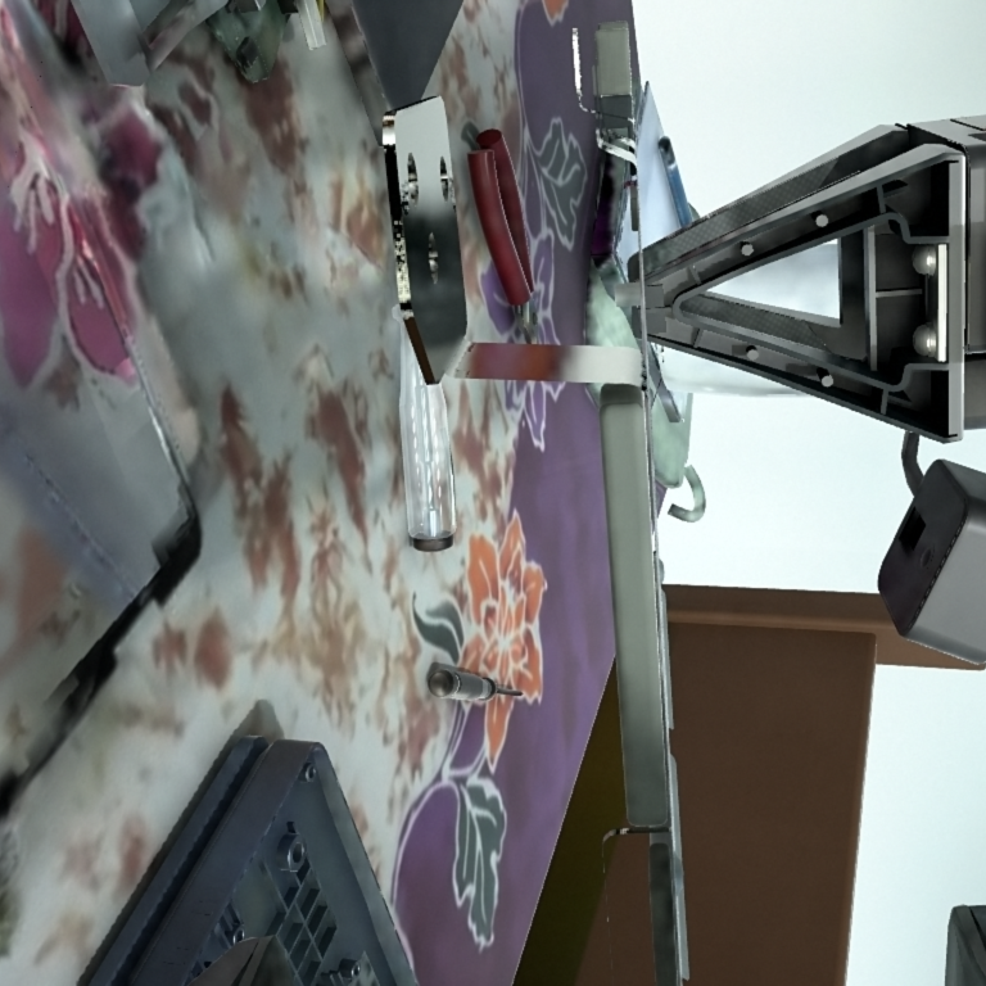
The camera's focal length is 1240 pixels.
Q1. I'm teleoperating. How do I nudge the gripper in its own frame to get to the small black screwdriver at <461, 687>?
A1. 4.3 cm left, 16.8 cm down and 31.2 cm forward

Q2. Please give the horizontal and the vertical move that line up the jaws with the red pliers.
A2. 3.7 cm left and 0.4 cm up

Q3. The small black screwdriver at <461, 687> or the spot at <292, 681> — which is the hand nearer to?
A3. the spot at <292, 681>

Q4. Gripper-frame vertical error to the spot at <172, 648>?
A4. 8.0 cm down

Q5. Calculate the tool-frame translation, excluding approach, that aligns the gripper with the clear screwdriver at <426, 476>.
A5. 5.2 cm left and 8.5 cm down

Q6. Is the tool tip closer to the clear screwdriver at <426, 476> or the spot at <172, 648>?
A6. the spot at <172, 648>

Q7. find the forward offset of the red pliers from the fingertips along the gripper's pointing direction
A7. 40.4 cm

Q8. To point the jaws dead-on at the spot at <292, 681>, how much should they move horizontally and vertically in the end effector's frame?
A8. 8.2 cm left and 11.6 cm down

